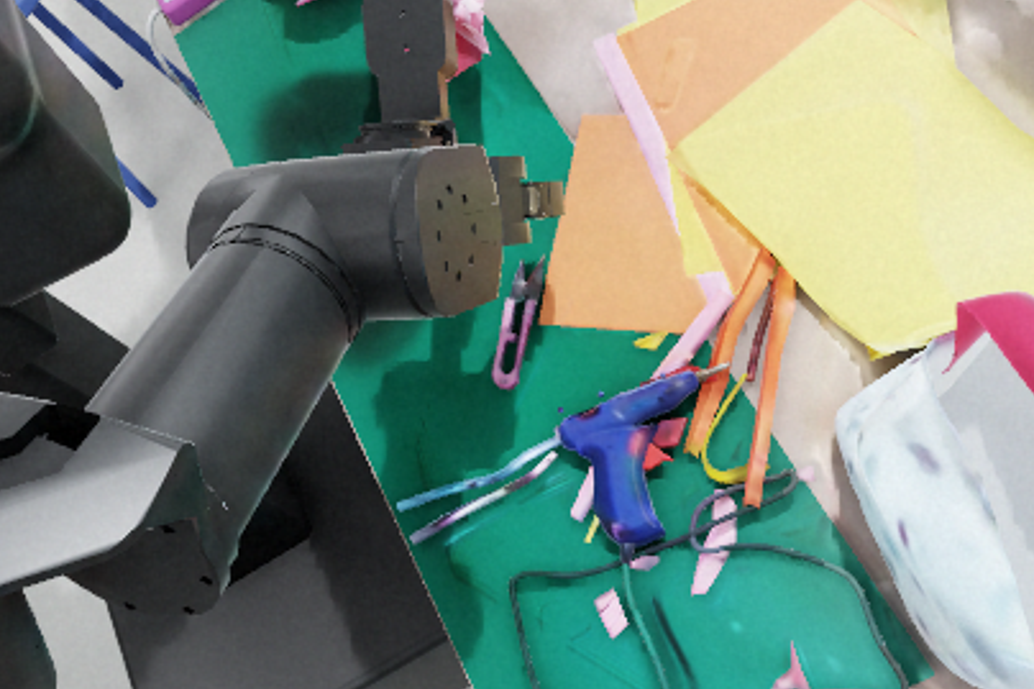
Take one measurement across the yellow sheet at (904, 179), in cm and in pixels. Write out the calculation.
True size ~ 21.0 cm
Endpoints: (802, 286), (985, 95)
Size in the image = sqrt((985 - 802)**2 + (286 - 95)**2) = 265 px
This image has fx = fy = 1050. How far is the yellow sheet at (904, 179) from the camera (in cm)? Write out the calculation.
Distance = focal length * true size / size in the image = 1050 * 21.0 / 265 = 83.2 cm
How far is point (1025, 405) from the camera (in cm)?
72.3
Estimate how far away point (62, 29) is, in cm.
205.2
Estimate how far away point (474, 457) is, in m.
0.853
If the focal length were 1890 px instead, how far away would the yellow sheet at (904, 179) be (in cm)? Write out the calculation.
Distance = focal length * true size / size in the image = 1890 * 21.0 / 265 = 149.8 cm
